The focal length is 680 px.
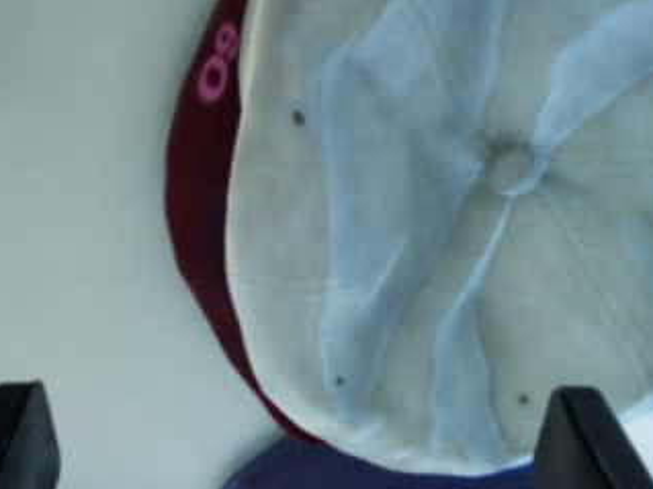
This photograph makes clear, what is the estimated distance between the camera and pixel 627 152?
0.638 ft

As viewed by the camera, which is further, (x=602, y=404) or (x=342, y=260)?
(x=342, y=260)

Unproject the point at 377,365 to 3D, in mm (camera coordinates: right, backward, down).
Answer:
(15, -203, 36)

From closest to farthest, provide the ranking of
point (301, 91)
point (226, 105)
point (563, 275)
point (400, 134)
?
point (301, 91), point (400, 134), point (563, 275), point (226, 105)

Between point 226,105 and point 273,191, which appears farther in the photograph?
point 226,105

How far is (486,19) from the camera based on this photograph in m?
0.174

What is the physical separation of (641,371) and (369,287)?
8.6 cm

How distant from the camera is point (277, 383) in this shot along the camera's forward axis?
205mm

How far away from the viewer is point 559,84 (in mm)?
182

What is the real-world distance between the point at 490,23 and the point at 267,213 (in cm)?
7.2

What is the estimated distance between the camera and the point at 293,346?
186 mm

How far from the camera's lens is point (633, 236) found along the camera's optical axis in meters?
0.201

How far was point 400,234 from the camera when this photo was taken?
186mm

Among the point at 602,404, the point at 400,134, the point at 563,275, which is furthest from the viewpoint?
the point at 563,275

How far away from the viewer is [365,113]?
16.6 centimetres

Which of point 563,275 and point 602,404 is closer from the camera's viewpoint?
point 602,404

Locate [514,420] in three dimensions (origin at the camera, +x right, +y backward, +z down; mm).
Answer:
(61, -222, 57)

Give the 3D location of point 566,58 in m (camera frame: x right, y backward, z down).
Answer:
(0.058, -0.173, -0.045)

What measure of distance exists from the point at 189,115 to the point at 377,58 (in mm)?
102

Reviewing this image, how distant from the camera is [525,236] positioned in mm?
210

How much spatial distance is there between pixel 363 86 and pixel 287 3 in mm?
25

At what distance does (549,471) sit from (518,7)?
107 mm

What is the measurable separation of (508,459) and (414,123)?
4.52 inches
